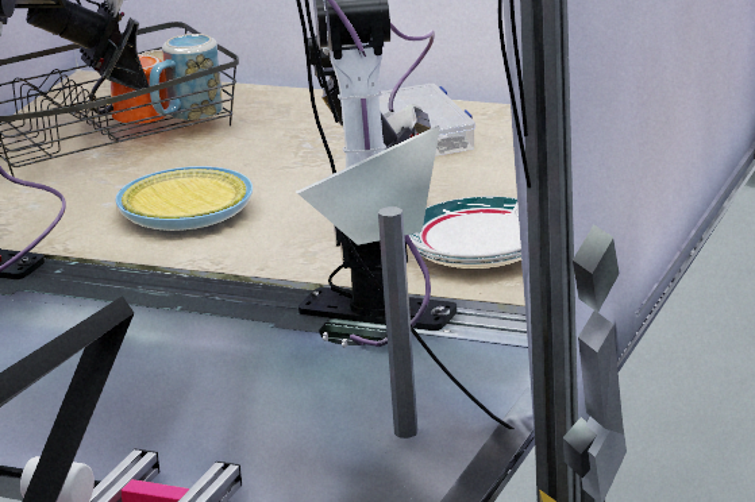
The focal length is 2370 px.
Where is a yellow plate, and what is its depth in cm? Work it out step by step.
Location: (165, 194)
Edge pixels: (121, 200), (247, 187)
Apparent size = √((247 − 121)² + (200 − 187)²) = 127 px
Actual size ≈ 17.9 cm
Depth = focal length × actual size ÷ apparent size = 2370 × 17.9 ÷ 127 = 334.0 cm
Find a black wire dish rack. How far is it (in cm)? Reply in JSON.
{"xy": [79, 105], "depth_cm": 353.4}
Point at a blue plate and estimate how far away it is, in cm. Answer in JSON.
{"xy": [215, 217], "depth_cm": 332.0}
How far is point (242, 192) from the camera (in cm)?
338.7
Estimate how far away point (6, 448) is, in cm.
276.2
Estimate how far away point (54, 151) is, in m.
3.67
